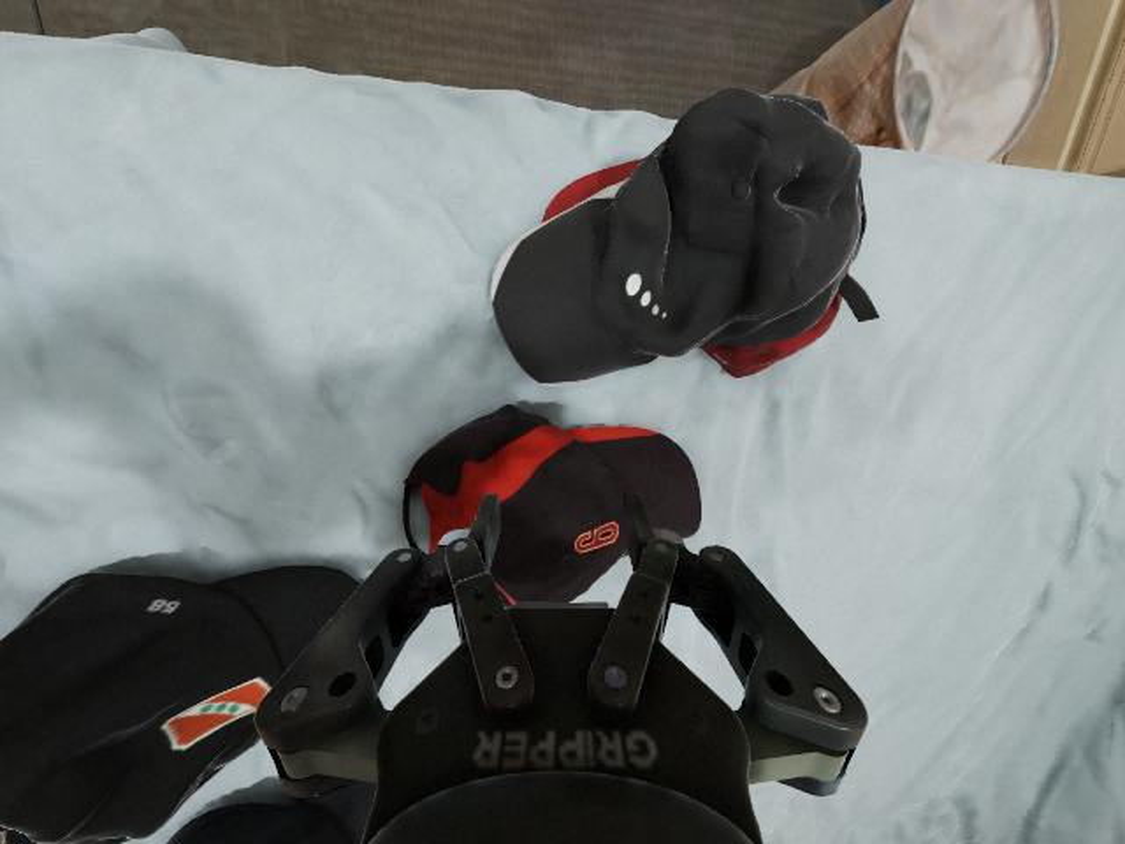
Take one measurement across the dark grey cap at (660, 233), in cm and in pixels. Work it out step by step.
Actual size: about 23.0 cm
Opposite edges: (495, 268), (862, 191)
Size in pixels = sqrt((862 - 495)^2 + (268 - 191)^2) = 375 px
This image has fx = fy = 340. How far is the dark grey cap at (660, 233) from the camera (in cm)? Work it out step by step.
Depth = focal length * actual size / size in pixels = 340 * 23.0 / 375 = 20.9 cm
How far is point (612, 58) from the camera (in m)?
0.905
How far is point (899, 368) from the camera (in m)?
0.368
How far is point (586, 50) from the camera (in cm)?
88.8
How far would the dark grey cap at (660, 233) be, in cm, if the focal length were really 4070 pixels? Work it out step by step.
Depth = focal length * actual size / size in pixels = 4070 * 23.0 / 375 = 249.6 cm
